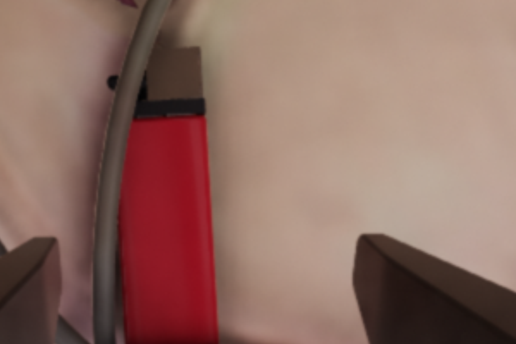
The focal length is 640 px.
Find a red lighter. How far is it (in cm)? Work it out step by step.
Location: (157, 231)
Edges: (118, 204), (211, 199)
Size in the image = √((211 - 118)² + (204 - 199)²) = 93 px
Actual size ≈ 2.3 cm
Depth = focal length · actual size / size in the image = 640 · 2.3 / 93 = 15.8 cm
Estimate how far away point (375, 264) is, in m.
0.100
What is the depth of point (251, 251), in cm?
16.7
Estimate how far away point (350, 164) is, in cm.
16.7
